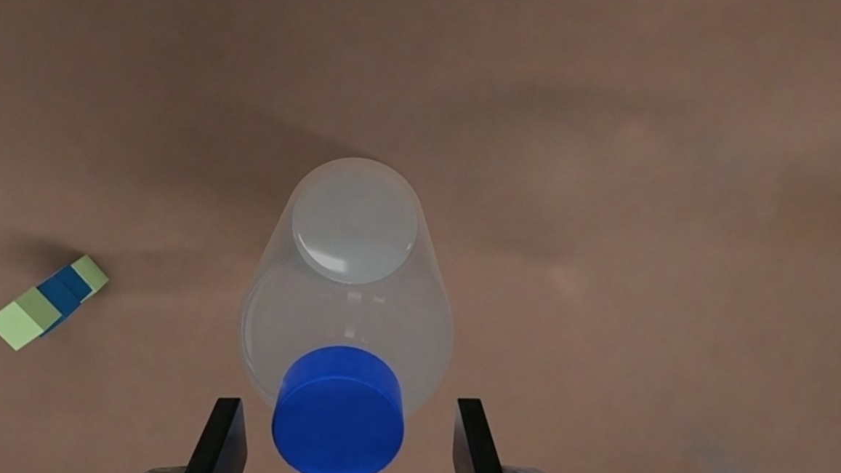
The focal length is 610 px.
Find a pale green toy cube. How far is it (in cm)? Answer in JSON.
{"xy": [97, 276], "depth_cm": 36.5}
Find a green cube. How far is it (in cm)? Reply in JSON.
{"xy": [19, 329], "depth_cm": 29.9}
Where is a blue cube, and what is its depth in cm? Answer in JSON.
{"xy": [64, 297], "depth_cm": 32.7}
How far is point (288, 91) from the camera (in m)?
0.33
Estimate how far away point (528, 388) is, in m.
0.41
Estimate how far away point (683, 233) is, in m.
0.36
